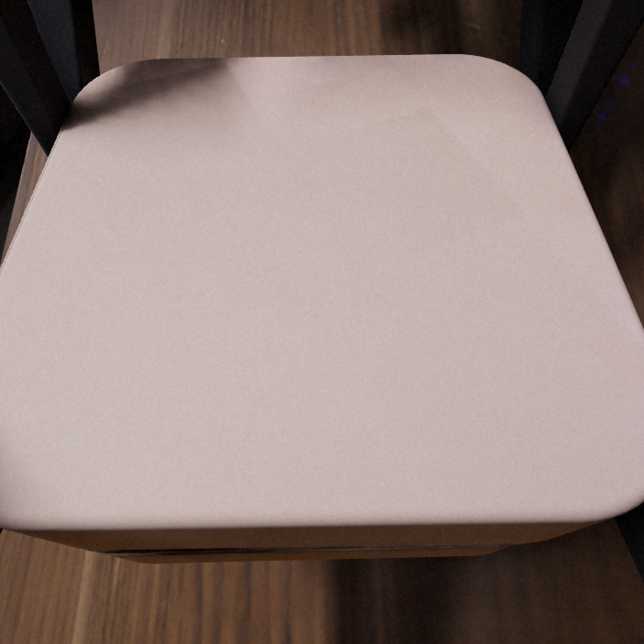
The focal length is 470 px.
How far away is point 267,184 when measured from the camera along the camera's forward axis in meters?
0.082

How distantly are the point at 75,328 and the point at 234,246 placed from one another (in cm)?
2.6

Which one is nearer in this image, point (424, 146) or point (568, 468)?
point (568, 468)

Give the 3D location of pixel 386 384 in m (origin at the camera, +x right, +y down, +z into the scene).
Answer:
(0.008, 0.008, 0.062)

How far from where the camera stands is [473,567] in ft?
0.437

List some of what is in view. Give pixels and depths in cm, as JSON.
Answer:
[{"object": "pale pink box", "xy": [392, 338], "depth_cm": 6.5}]

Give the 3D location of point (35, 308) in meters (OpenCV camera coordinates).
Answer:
(-0.042, -0.002, 0.069)

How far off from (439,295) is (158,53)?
285 mm

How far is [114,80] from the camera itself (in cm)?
10.0

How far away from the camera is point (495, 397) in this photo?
61mm

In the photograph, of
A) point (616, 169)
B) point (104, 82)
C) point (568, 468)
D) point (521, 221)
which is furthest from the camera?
point (616, 169)

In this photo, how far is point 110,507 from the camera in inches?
2.11

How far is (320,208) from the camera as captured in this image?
7.9 cm

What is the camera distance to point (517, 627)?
0.408 ft

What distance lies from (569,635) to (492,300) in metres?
0.106

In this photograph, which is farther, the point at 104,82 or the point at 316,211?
the point at 104,82

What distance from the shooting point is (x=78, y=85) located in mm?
101

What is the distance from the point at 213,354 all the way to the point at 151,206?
32 mm
